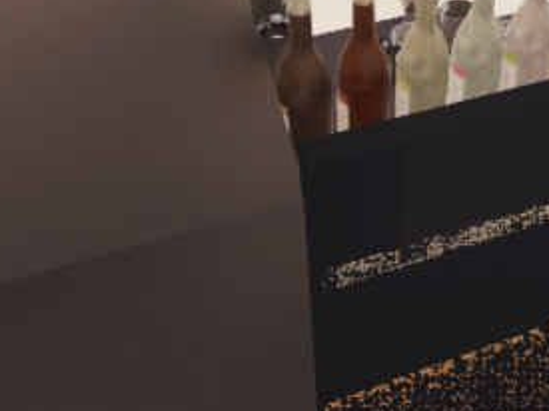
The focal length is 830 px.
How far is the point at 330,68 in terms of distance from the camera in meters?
1.301

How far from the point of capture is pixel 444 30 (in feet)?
4.261

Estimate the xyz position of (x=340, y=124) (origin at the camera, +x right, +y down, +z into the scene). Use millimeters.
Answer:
(85, -105, 1060)

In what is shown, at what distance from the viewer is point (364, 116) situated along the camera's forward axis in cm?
102.5

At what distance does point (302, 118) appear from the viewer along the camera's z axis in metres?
1.007

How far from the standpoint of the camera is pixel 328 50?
1.335 m

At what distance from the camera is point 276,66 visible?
111.1cm

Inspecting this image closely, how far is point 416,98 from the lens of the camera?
1031mm

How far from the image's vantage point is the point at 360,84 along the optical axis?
3.252ft

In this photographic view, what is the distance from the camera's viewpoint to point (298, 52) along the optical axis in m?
0.959
